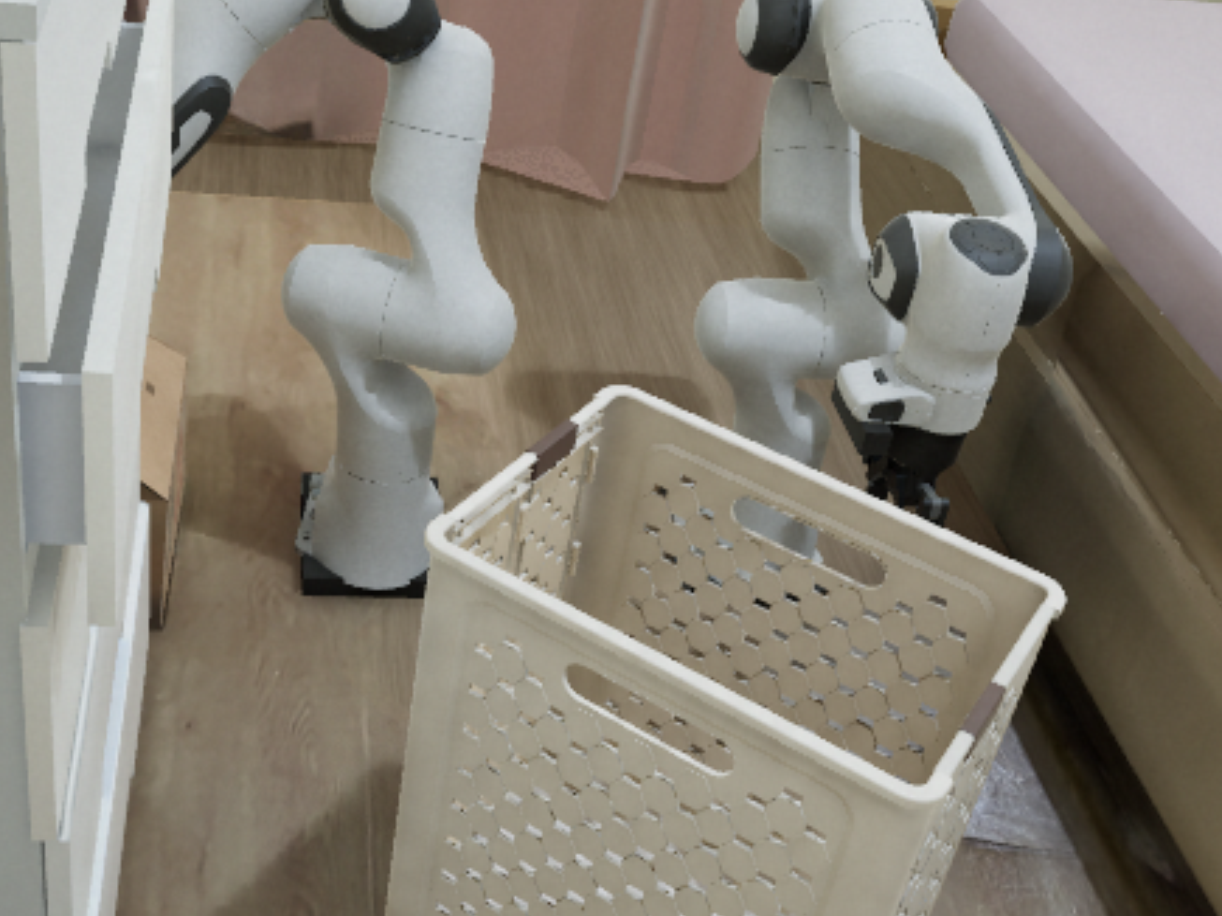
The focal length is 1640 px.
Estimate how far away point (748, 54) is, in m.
1.77
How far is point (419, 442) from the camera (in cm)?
181.6
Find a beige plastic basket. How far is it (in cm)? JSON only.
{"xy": [698, 894], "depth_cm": 120.1}
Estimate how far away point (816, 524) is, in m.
1.34
